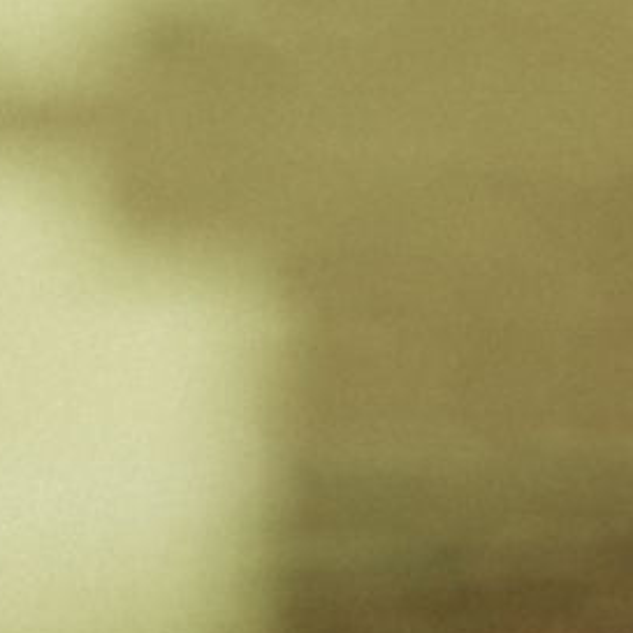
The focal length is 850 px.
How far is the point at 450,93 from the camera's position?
61mm

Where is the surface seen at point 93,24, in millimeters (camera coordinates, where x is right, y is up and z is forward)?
(-14, 18, 62)

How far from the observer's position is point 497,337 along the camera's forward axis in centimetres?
5.7

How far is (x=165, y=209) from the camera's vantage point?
59 mm

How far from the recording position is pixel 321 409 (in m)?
0.06

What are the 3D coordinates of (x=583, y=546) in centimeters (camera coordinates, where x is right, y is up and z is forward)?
(1.9, -1.6, 5.6)

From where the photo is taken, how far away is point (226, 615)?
5.8 centimetres

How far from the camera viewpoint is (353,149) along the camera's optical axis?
0.06 m

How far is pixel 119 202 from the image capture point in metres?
0.06

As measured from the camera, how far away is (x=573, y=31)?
6.1 centimetres

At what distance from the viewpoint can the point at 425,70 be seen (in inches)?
2.40

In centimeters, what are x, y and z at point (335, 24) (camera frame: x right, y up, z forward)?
(0.2, 1.9, 6.2)
